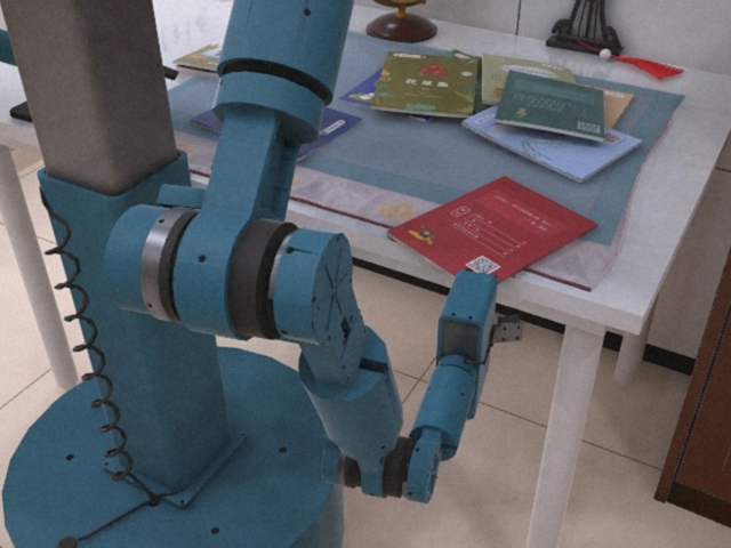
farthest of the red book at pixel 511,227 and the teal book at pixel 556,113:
the teal book
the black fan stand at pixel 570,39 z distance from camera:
160 centimeters
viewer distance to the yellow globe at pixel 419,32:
165 centimeters
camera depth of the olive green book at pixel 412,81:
141 centimeters
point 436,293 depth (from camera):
219 centimeters
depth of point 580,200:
114 centimeters
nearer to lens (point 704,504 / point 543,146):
point 543,146
